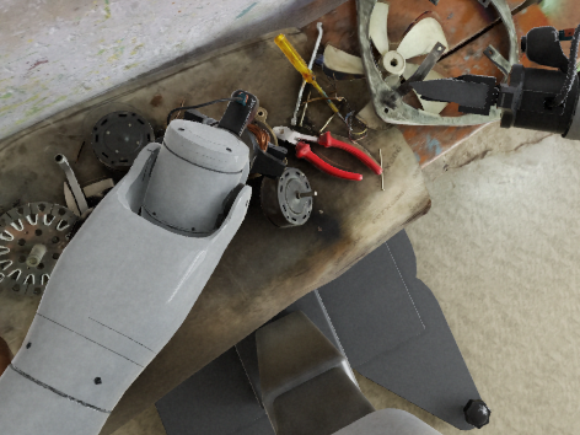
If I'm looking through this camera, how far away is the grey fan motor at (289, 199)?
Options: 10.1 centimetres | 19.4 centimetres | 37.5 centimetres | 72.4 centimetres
72.4 centimetres
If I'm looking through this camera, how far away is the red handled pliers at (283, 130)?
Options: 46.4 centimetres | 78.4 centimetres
78.4 centimetres
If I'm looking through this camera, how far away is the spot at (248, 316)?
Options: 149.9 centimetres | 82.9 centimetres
82.9 centimetres
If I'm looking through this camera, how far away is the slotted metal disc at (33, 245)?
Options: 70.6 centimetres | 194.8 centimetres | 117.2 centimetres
70.6 centimetres
